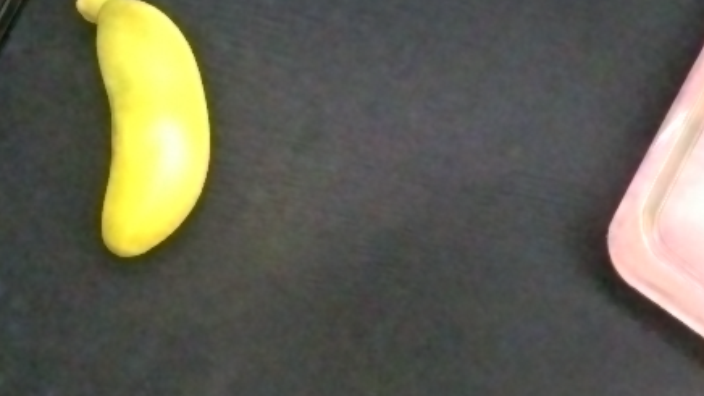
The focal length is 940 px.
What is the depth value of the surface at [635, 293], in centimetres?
29.4 centimeters.
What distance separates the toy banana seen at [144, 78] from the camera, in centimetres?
29.7 centimeters.
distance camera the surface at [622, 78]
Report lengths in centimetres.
31.5 centimeters.
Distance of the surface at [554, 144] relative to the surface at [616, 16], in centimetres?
5.2 centimeters.
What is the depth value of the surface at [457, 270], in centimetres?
30.2 centimeters.
